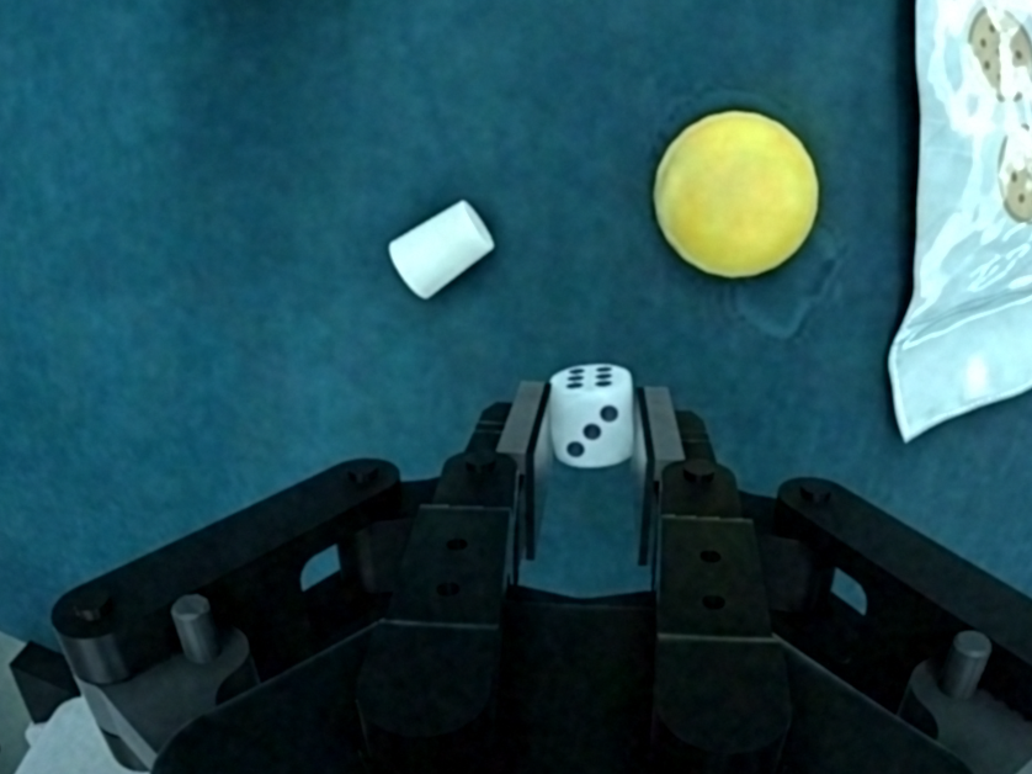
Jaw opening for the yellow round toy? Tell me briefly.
Approximately 4.5 centimeters.
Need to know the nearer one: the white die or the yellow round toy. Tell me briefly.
The white die is nearer.
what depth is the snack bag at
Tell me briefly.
About 17.1 centimeters from the camera.
